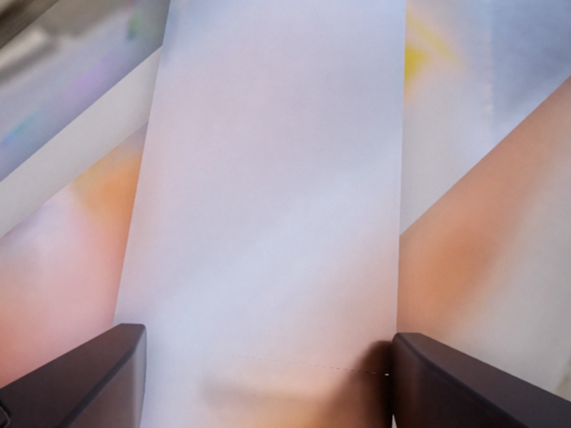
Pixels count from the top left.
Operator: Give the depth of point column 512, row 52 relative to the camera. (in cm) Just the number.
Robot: 13.1
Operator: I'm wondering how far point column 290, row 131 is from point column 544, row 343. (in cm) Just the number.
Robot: 5.6
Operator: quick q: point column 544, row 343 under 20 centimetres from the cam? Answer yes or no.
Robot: Yes
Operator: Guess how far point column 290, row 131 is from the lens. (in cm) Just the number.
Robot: 12.0
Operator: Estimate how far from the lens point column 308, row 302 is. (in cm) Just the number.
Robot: 11.1
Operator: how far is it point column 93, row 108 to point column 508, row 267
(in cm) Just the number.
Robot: 8.0
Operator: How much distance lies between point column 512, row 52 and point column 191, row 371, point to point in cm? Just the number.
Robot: 8.3
